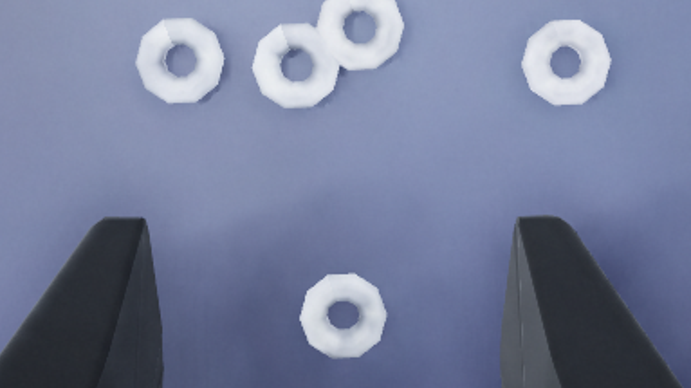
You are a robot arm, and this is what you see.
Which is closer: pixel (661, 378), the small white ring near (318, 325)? Pixel (661, 378)
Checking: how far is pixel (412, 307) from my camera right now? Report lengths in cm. 11.3 cm
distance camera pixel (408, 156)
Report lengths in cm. 11.2 cm
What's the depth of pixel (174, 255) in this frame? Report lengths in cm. 11.3 cm
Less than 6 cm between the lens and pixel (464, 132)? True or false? False
